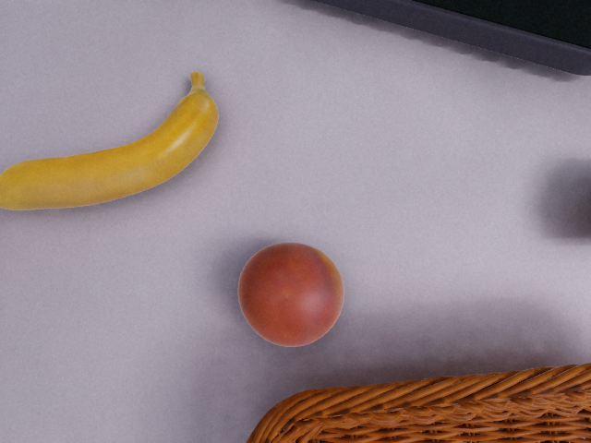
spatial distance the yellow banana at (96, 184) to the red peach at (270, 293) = 146 millimetres
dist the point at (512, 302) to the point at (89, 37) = 446 millimetres
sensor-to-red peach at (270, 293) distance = 138 millimetres
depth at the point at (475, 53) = 247 millimetres
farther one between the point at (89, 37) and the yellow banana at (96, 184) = the point at (89, 37)
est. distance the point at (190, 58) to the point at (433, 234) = 274 millimetres
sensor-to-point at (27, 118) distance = 233 millimetres
